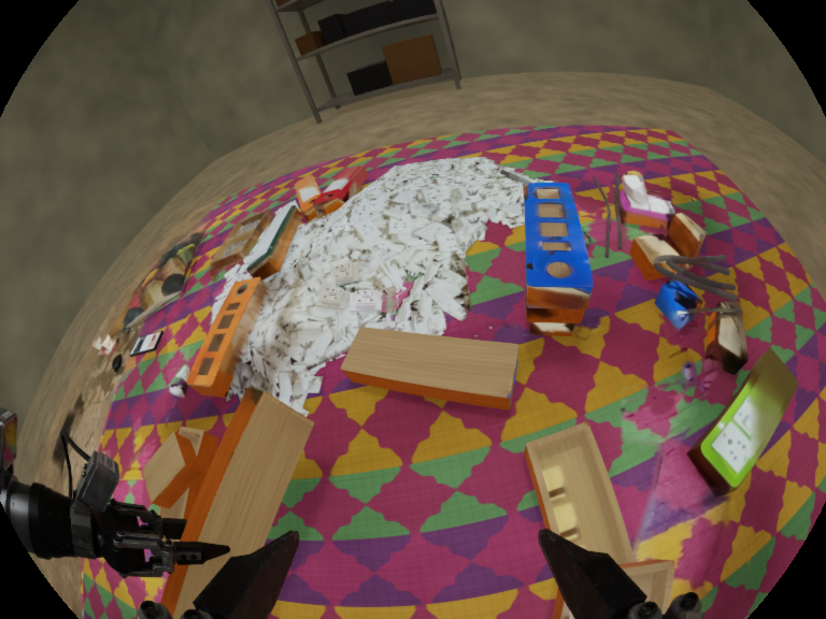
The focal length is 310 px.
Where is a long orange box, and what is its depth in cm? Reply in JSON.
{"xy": [232, 296], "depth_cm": 55.5}
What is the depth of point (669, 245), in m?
0.417
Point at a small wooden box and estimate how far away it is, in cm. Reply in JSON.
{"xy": [165, 466], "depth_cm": 34.1}
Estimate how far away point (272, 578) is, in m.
0.071
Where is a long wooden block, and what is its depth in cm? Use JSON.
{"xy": [492, 387], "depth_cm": 36.1}
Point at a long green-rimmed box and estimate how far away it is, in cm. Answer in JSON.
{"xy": [265, 262], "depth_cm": 60.1}
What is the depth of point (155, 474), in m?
0.334
